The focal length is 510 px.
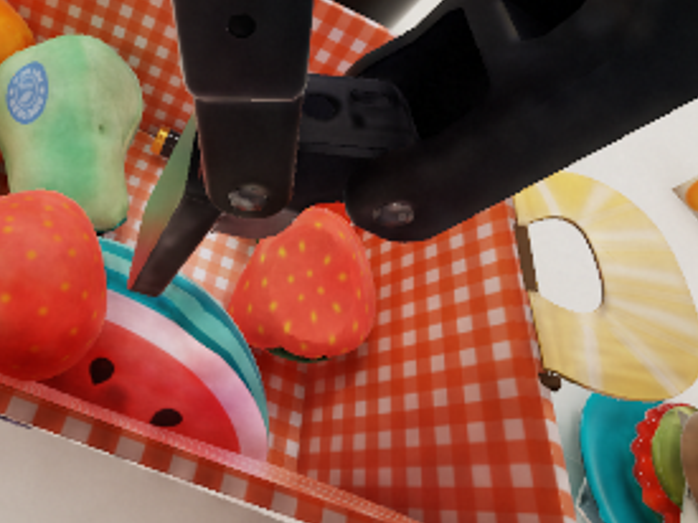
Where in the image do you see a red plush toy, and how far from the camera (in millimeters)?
[6,311], 97 millimeters

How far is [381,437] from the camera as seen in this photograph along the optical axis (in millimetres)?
188

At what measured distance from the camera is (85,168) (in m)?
0.162

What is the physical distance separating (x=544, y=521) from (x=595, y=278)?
0.851ft

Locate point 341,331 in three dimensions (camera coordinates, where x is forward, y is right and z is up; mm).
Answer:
(184, -7, -21)

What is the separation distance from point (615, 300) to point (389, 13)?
0.160m

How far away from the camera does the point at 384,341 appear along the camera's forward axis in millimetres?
205

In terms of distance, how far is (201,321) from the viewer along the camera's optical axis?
162 millimetres

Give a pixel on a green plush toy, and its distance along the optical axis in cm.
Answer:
(69, 110), 15.6 cm

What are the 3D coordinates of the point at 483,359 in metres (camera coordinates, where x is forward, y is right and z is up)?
(0.176, 0.034, -0.025)

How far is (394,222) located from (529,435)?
10.4cm

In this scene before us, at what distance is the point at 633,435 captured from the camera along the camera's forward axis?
32.9cm

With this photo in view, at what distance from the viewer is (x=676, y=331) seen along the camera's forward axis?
0.178 meters

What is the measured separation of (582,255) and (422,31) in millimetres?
339

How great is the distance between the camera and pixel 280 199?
0.220ft

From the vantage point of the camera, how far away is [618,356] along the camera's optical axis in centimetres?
17.1

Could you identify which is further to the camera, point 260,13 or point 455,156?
point 455,156
